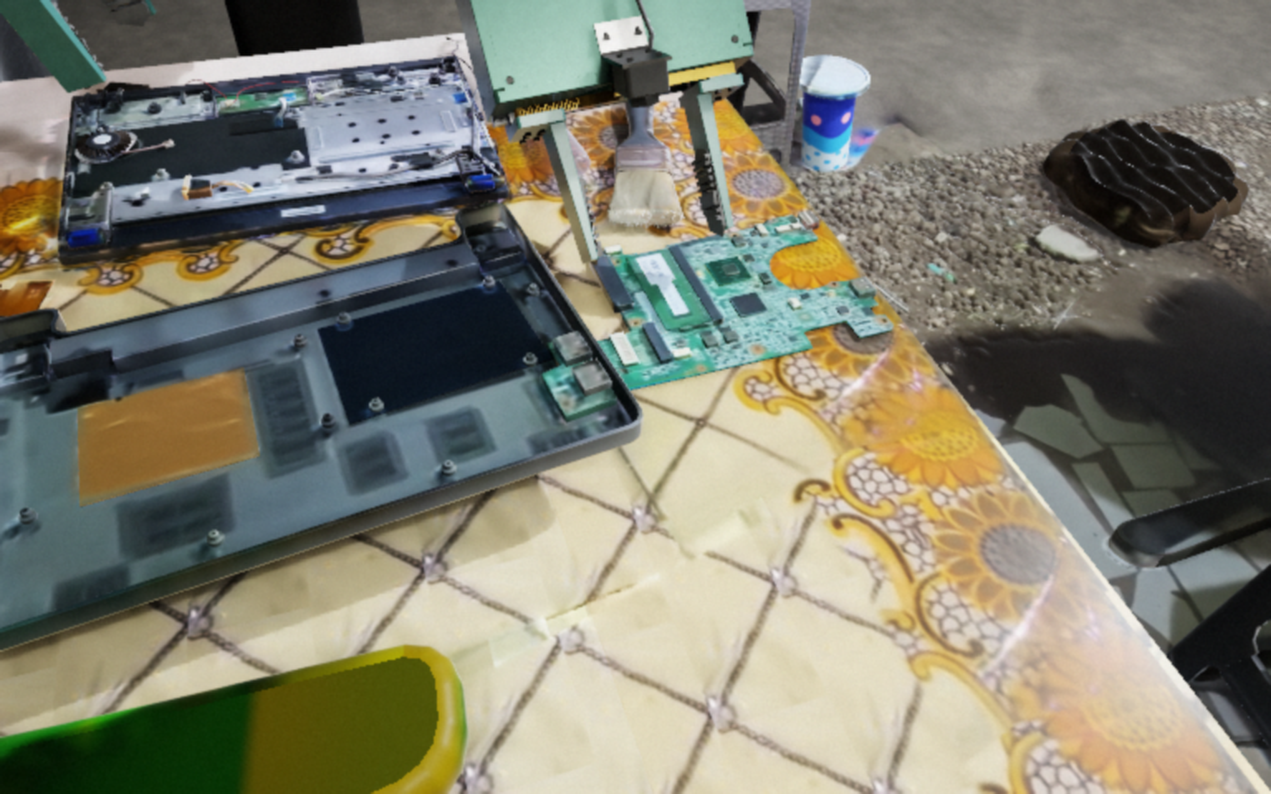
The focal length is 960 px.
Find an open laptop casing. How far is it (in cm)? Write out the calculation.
Location: (272, 126)
Edge pixels: (63, 181), (482, 117)
Span in pixels = sqrt((482 - 63)^2 + (181 - 117)^2) = 424 px
Real span ≈ 27.2 cm
Depth = focal length * real span / span in pixels = 960 * 27.2 / 424 = 61.6 cm
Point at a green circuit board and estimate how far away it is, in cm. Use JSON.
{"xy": [735, 286], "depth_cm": 58.1}
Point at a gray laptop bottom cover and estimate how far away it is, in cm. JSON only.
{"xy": [376, 420], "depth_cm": 45.0}
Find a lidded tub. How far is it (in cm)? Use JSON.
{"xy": [815, 73], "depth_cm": 221.6}
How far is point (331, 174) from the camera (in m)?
0.621
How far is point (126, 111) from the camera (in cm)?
67.2
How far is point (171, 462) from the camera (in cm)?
42.7
